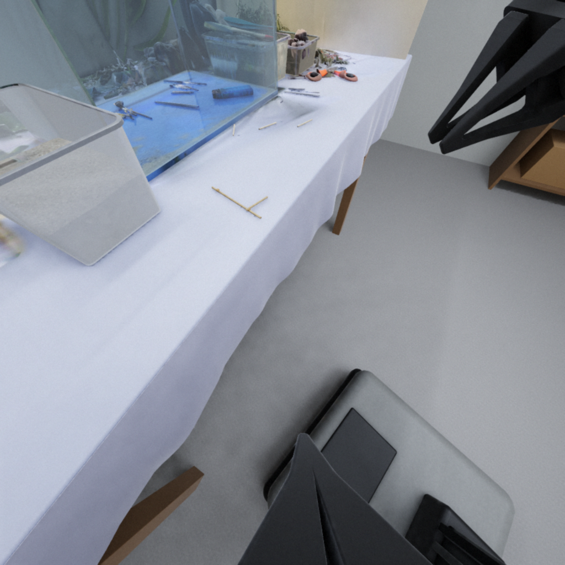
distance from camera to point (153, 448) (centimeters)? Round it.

The depth is 21 centimetres.

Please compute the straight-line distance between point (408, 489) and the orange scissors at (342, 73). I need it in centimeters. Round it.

Best guess: 107 centimetres.

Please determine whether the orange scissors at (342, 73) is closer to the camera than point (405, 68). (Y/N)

Y

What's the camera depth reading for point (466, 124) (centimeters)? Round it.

18 centimetres or so.

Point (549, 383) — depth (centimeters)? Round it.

Roughly 84 centimetres from the viewpoint.

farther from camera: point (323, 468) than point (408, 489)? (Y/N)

N

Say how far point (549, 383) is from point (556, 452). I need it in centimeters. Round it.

About 25 centimetres, straight-line.

